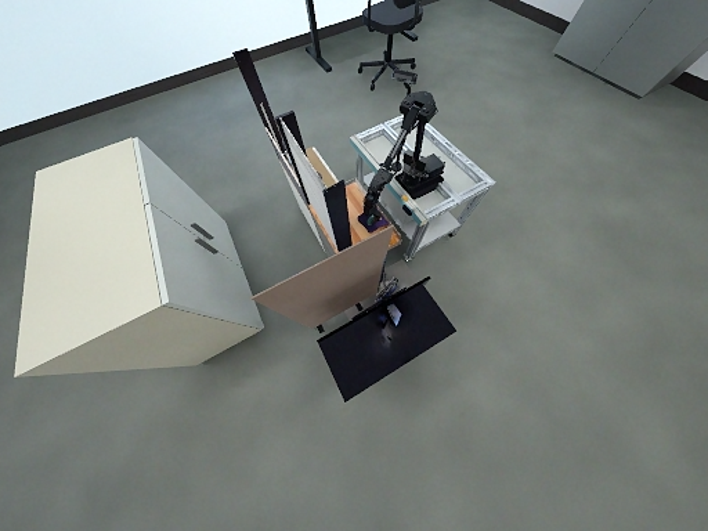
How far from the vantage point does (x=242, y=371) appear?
3.922ft

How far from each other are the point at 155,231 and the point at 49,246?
0.37 metres

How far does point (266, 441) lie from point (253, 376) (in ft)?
1.04

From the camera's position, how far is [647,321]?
3.937ft

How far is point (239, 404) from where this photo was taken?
1131mm

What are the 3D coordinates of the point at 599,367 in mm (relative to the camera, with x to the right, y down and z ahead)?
(1319, 546, 1123)

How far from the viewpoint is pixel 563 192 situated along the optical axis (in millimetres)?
1577

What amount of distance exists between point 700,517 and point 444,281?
54.95 inches

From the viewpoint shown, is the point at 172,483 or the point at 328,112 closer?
the point at 172,483

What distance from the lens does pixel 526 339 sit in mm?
1192

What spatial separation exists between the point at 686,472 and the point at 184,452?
2.37 meters

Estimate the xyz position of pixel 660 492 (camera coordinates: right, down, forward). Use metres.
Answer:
(1.355, 1.007, 0.924)

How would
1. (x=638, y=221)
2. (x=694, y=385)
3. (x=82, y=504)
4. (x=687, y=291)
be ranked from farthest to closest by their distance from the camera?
(x=638, y=221)
(x=687, y=291)
(x=694, y=385)
(x=82, y=504)

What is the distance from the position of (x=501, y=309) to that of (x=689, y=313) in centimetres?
104.8

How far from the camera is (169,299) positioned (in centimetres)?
64.3

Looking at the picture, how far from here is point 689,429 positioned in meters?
1.00

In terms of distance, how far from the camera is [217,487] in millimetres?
1001

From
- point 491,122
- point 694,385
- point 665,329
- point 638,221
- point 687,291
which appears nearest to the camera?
point 694,385

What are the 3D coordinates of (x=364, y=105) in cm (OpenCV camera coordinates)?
(10.4, -160.9, 210.4)

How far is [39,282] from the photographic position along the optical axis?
2.225 feet

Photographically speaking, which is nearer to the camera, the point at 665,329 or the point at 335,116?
the point at 665,329

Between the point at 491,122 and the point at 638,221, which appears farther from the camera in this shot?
the point at 491,122

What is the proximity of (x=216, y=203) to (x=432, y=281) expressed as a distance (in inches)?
69.31
